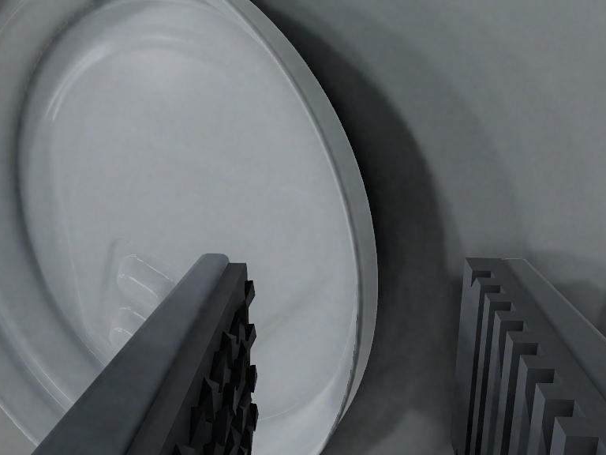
> Please verify whether the lens is less than 23 centimetres from the spot at 97,30. (Y/N)
Y.
> How much distance lies between the spot at 82,342 and the spot at 97,30, point to point? No need to be exact. Spell it out.
Seven centimetres.
> Next: depth of the spot at 176,54 minus depth of the spot at 544,201. No need to be exact. Spell it out.
Two centimetres.
> hey which is further back, the spot at 82,342 or the spot at 333,448
The spot at 82,342.
> Estimate, in the real 3D scene, the distance from the spot at 176,54 to the spot at 544,201. No need to be exact. Spell it out.
Six centimetres.
> Now find how far the spot at 333,448 is from the spot at 231,144. No need to be exact. Spell it out.
Six centimetres.
